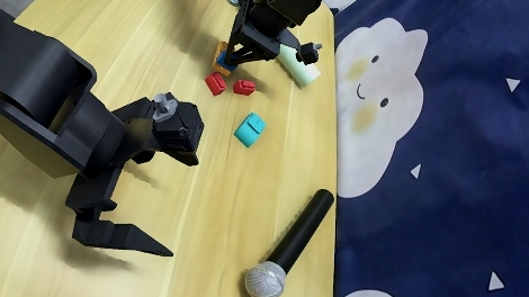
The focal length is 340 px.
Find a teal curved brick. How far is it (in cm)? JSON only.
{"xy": [242, 134], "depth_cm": 51.2}
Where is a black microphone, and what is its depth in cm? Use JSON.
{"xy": [283, 259], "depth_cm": 40.9}
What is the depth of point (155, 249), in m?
0.249
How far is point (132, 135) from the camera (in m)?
0.234
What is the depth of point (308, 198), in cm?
55.5
